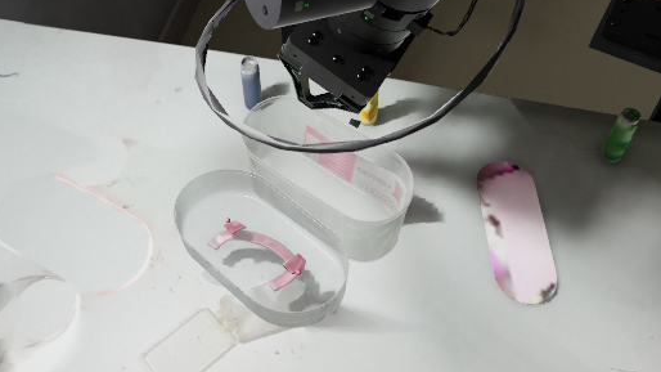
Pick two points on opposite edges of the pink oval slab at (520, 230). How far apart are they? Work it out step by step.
True size: about 5.0 cm
Endpoints: (487, 239), (545, 225)
Size in the image = sqrt((545 - 487)^2 + (239 - 225)^2) = 60 px
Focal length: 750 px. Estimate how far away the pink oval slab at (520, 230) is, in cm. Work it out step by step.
Depth = focal length * true size / size in the image = 750 * 5.0 / 60 = 62.5 cm
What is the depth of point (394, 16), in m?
0.438
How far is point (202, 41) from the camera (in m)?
0.461
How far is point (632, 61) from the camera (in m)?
0.712
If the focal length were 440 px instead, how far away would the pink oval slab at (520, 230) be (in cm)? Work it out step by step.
Depth = focal length * true size / size in the image = 440 * 5.0 / 60 = 36.7 cm
